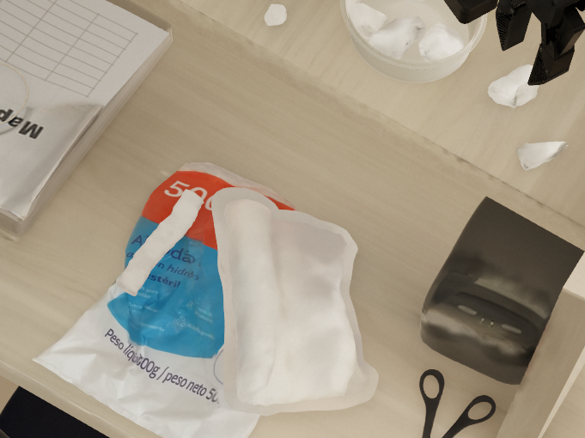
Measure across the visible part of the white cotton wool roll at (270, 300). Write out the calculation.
Physical size ~ 14.4 cm
Edges: (223, 303), (349, 295)
Size in the image = sqrt((349 - 223)**2 + (303 - 295)**2) = 126 px
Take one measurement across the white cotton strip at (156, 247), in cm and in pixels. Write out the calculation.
Physical size ~ 14.7 cm
Edges: (122, 290), (198, 195)
Size in the image = sqrt((198 - 122)**2 + (290 - 195)**2) = 122 px
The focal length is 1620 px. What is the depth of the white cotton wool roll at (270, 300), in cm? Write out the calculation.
Depth = focal length * physical size / size in the image = 1620 * 14.4 / 126 = 185.1 cm
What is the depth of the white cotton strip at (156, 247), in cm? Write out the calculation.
Depth = focal length * physical size / size in the image = 1620 * 14.7 / 122 = 195.2 cm
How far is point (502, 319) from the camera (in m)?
1.814
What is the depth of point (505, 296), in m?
1.820
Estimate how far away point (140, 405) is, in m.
1.784
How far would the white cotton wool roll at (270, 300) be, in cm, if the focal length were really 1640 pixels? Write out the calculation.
Depth = focal length * physical size / size in the image = 1640 * 14.4 / 126 = 187.4 cm
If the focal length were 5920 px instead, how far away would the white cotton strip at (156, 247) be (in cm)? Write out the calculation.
Depth = focal length * physical size / size in the image = 5920 * 14.7 / 122 = 713.3 cm
